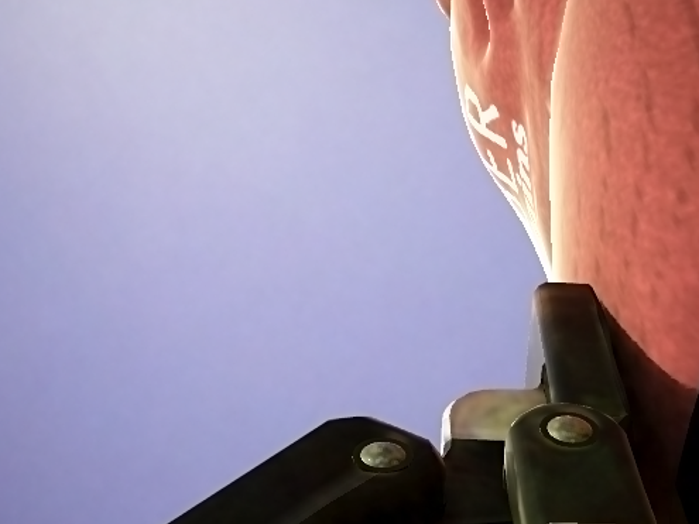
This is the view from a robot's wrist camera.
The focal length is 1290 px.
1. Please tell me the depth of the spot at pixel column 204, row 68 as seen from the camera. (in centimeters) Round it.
70
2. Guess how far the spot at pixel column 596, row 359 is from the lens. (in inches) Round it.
6
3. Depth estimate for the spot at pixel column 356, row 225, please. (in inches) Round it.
26
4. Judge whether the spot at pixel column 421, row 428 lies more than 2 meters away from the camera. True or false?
false
